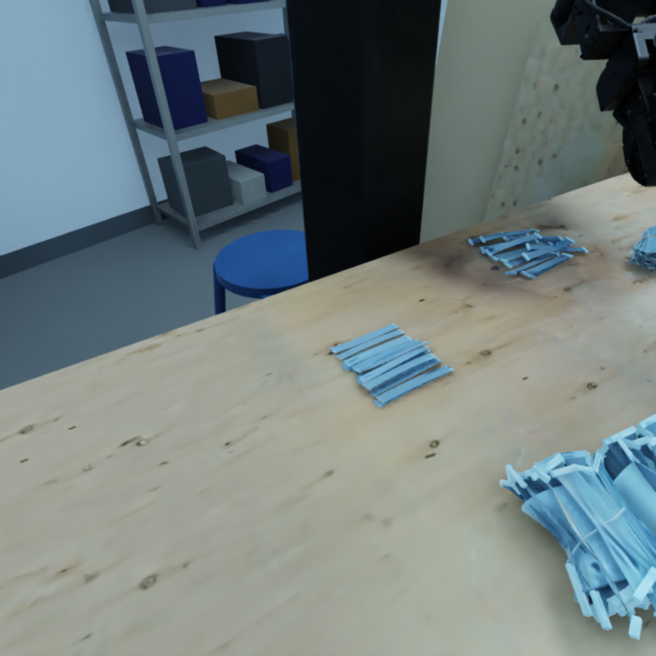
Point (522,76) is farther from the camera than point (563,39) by 53.9 cm.
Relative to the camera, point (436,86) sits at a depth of 142.5 cm.
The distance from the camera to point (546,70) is 111.5 cm.
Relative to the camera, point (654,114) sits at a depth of 49.0 cm.
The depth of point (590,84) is 103.7 cm.
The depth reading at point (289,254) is 126.5 cm.
